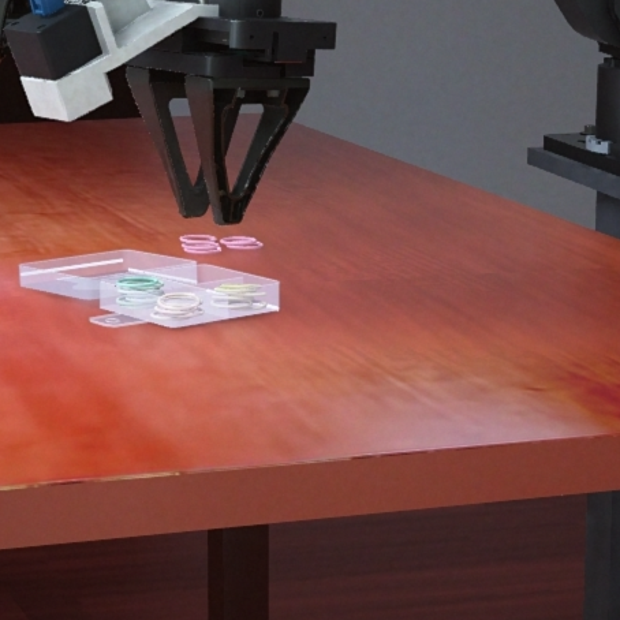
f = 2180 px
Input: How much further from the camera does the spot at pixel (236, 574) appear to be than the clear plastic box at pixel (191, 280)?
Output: 0.717 metres.
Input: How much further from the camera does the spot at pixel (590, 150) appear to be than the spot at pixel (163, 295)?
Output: 0.465 metres.
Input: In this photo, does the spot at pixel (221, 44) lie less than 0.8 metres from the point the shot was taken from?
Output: No.
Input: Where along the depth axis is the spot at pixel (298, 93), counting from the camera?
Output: 1.047 metres.
